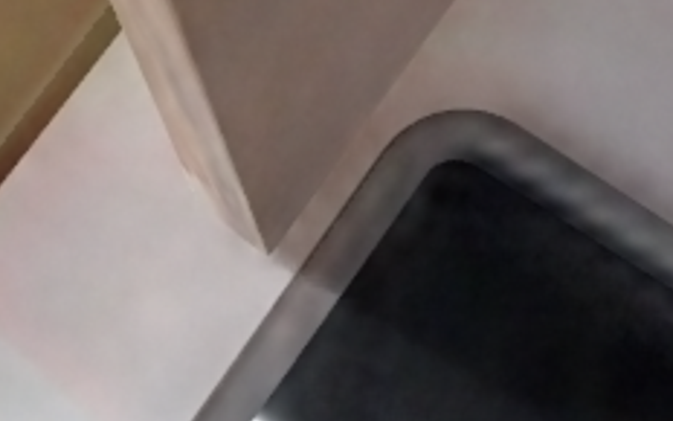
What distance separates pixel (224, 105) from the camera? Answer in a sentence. The z-distance from the camera to pixel (224, 105) is 6.1 inches.
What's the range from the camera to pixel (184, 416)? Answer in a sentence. The estimated depth of pixel (184, 416) from the camera is 8.9 inches.
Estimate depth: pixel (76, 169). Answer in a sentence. The distance between the lens and pixel (76, 169) is 9.2 inches.
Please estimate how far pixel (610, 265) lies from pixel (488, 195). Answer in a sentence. Between pixel (610, 265) and pixel (488, 195), the distance is 0.8 inches.
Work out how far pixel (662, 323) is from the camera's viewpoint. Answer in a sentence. Pixel (662, 323) sits 8.8 inches from the camera.
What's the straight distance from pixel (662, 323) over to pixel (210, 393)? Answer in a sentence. A string stretched from pixel (662, 323) to pixel (210, 393) would measure 2.6 inches.
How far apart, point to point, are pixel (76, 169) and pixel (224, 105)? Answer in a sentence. Pixel (76, 169) and pixel (224, 105) are 3.3 inches apart.
